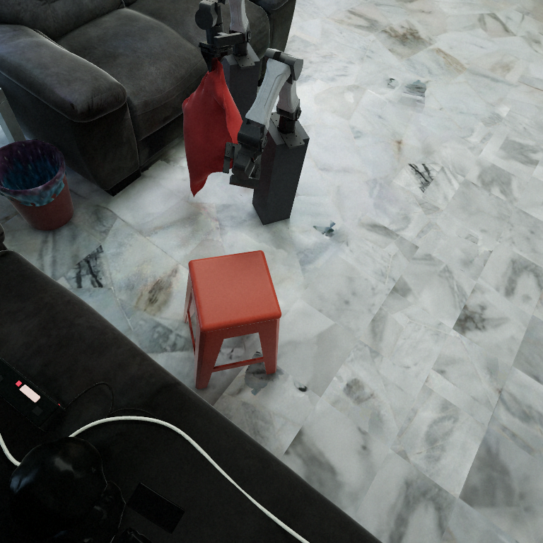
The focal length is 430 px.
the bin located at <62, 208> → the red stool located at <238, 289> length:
0.99 meters
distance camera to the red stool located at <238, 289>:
1.30 meters
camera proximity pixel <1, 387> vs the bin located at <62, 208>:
Pixel <1, 387>
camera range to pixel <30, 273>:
1.26 meters
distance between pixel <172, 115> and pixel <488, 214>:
1.67 meters
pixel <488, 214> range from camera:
2.23 meters
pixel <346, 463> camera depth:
1.51 meters
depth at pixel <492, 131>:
2.60 meters
